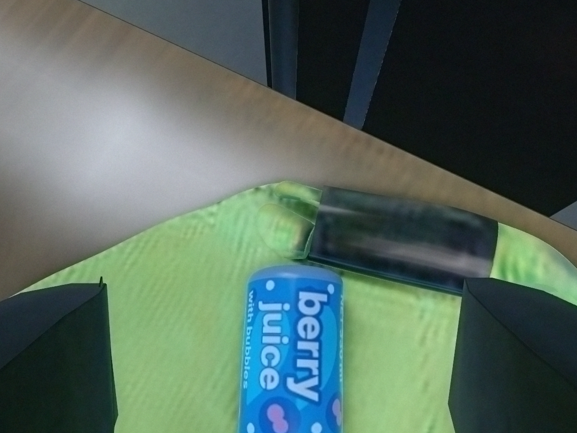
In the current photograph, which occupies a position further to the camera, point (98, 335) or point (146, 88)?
point (146, 88)

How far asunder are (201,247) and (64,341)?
6.2 cm

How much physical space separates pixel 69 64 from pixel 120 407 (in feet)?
0.32

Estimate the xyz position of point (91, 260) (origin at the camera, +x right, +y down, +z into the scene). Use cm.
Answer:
(-4.9, 1.1, 11.7)

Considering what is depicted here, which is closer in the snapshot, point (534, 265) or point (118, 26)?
point (534, 265)

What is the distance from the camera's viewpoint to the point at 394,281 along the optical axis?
0.11 metres

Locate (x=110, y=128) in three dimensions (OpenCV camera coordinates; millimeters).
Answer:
(-50, -25, 132)

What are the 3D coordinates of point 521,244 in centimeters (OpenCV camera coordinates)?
(5.5, 0.7, 11.0)

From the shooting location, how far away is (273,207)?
0.389ft

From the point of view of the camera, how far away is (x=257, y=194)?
11.9 centimetres

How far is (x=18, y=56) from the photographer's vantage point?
0.14 m

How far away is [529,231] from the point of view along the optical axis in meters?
0.12

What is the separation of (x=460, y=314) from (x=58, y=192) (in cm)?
10.5

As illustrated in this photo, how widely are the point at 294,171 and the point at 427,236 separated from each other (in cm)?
4.0

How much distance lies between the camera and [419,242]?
0.358 ft

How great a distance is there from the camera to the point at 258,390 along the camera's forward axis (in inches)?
3.55

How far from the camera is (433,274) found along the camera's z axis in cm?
10.9

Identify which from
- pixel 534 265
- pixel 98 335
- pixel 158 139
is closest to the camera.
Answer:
pixel 98 335

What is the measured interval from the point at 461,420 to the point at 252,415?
0.129ft

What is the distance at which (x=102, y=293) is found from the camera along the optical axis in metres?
0.07

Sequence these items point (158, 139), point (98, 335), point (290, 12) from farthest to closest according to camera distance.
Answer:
point (290, 12) > point (158, 139) > point (98, 335)

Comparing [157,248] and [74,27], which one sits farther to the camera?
[74,27]
